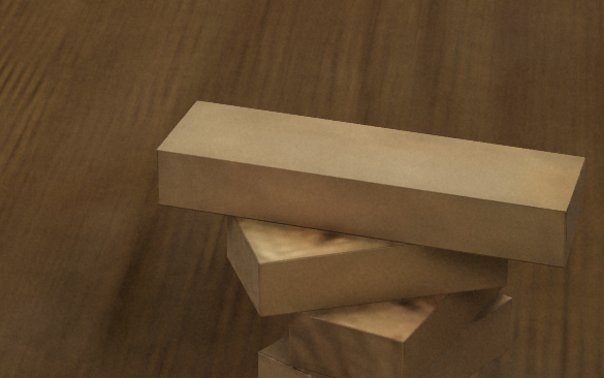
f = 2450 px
is the rectangular block at pixel (392, 202) further away than 350 mm from cam
A: No B: Yes
B: Yes
What distance separates the small wooden block at pixel (273, 277) from the rectangular block at pixel (392, 202)?
A: 62 mm B: 32 mm
B: 32 mm
In terms of distance from the camera, does the point at (50, 243) exceed the point at (490, 230)?
A: No B: Yes
B: Yes
How far away from the viewer does the point at (561, 43) sit?
A: 842 mm B: 2674 mm C: 1501 mm D: 4764 mm
A: 842 mm
Estimate the distance between the camera and the small wooden block at pixel (273, 277).
A: 1088 mm B: 772 mm C: 548 mm D: 389 mm
C: 548 mm
Calculate the distance from the point at (50, 243) to the point at (484, 345).
A: 37 mm B: 168 mm C: 79 mm
B: 168 mm
I'm wondering how far the point at (571, 166) is from the point at (561, 43).
A: 288 mm B: 153 mm
A: 288 mm
Camera distance of the point at (571, 166)?
A: 559 mm B: 270 mm
A: 559 mm
